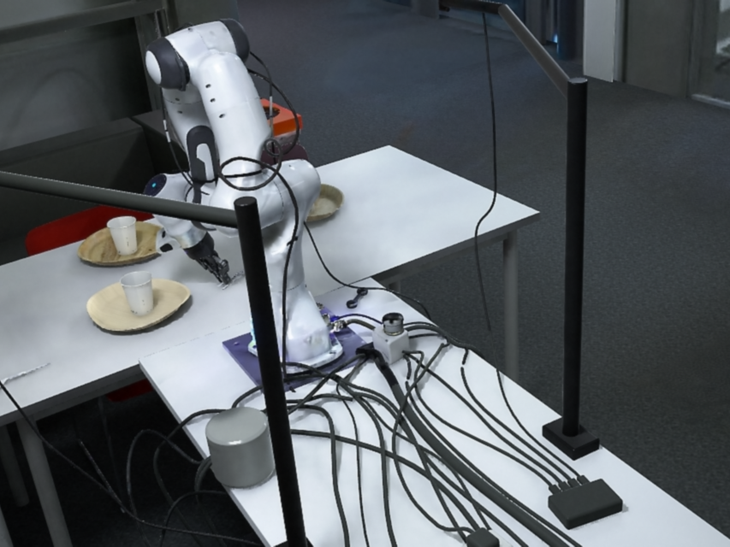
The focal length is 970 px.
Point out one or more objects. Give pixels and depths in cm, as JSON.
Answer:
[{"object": "grey cylindrical canister", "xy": [246, 435], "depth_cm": 167.9}, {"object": "white cup", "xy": [123, 230], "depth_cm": 261.6}]

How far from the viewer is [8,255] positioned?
3.584m

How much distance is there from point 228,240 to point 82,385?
722mm

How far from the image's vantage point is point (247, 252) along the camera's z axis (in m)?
1.259

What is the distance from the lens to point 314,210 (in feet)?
9.261

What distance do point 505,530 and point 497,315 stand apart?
6.970ft

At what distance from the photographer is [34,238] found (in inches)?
111.07

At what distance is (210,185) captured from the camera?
2147 millimetres

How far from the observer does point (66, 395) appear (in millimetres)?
2088

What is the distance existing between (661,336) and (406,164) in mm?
1130

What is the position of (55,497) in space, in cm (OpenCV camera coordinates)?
(-71.1, 51.5, 221.5)

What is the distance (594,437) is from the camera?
1.715m

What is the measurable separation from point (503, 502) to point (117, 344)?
3.457 feet

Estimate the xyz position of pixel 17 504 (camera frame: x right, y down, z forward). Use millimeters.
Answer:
(-1040, 693, 2890)

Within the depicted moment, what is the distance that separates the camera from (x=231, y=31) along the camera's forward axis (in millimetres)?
1959

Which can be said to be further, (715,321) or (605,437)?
(715,321)

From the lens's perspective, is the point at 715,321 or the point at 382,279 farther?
the point at 715,321

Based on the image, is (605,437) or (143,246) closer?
(143,246)
